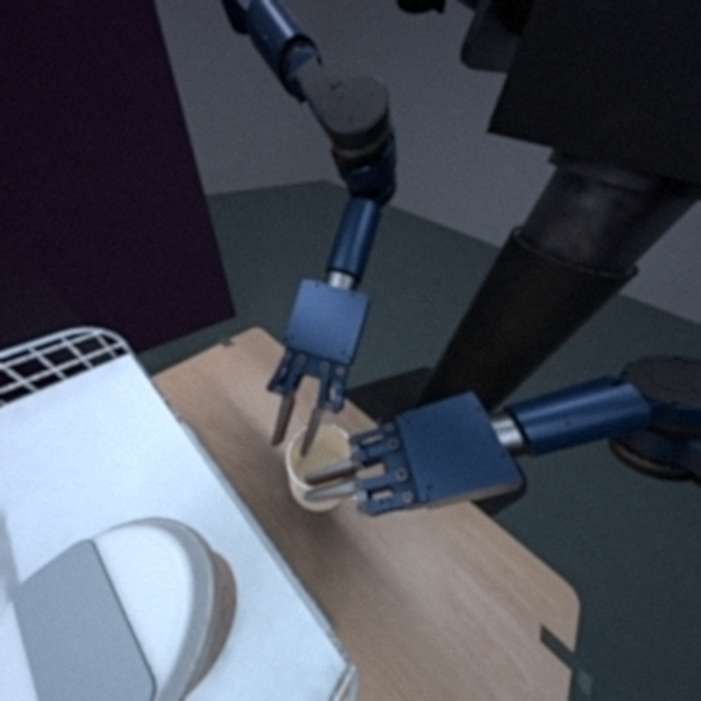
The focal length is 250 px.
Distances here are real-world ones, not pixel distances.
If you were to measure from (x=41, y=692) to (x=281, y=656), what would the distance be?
5.40 inches

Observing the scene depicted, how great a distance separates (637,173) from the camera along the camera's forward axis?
22.9 cm

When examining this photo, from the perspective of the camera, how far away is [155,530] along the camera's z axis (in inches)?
4.64

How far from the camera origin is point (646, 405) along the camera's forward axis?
0.191m

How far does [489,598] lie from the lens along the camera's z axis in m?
0.354

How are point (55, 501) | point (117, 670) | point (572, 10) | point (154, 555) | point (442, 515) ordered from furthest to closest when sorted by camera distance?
point (442, 515)
point (572, 10)
point (55, 501)
point (154, 555)
point (117, 670)

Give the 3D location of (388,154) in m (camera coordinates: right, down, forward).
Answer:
(0.038, -0.198, 0.251)

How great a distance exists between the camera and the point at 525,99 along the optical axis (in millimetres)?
282

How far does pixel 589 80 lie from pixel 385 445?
1.303ft

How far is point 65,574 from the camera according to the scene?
0.337ft

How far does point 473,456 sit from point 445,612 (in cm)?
29.5

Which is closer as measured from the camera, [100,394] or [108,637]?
[108,637]

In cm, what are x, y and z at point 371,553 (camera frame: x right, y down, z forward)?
(3.2, 30.4, 37.3)

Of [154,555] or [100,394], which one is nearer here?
[154,555]

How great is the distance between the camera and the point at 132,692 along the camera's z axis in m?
0.086

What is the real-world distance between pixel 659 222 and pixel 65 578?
0.512 metres

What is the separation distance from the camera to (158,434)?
0.257 m

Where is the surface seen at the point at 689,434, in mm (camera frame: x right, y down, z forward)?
(265, 66, 195)

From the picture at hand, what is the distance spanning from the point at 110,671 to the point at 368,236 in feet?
1.111

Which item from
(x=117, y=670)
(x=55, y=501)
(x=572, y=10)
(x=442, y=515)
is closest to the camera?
(x=117, y=670)

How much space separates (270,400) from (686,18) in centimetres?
64.4

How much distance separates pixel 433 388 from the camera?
56.2 centimetres
